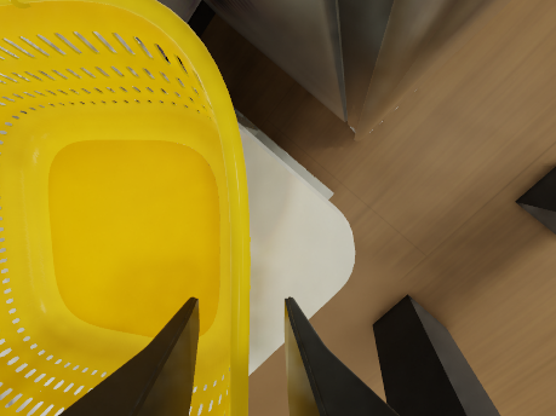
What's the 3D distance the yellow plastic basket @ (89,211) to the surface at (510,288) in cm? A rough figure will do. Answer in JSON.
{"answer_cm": 102}

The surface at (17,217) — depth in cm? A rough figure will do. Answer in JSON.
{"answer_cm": 18}

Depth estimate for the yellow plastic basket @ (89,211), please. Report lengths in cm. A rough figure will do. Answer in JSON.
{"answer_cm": 18}

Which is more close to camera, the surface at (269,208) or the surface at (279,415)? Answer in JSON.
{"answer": "surface at (269,208)"}

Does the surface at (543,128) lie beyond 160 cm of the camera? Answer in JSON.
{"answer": false}

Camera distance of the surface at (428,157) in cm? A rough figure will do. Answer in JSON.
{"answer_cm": 86}

